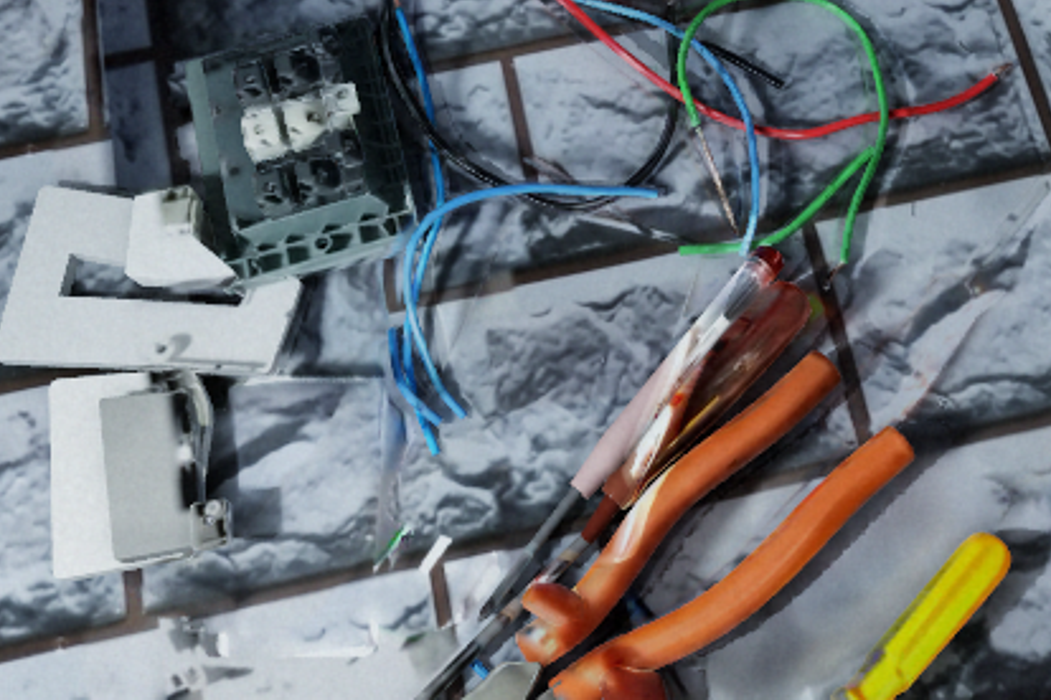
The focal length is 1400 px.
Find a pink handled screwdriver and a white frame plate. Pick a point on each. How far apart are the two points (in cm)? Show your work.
Pink handled screwdriver: pixel (615, 450), depth ≈ 47.5 cm
White frame plate: pixel (227, 341), depth ≈ 49.3 cm
Gap in the image plane ≈ 14.2 cm
Depth gap = 49.3 - 47.5 = 1.8 cm
Total distance = sqrt(gap in the image plane^2 + depth gap^2) = sqrt(14.2^2 + 1.8^2) = 14.3 cm
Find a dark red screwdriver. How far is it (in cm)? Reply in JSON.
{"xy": [783, 320], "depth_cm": 48.3}
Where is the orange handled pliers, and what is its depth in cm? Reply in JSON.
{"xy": [666, 500], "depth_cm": 46.4}
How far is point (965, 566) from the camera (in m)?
0.455
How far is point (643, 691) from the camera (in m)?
0.441
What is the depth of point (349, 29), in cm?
53.6
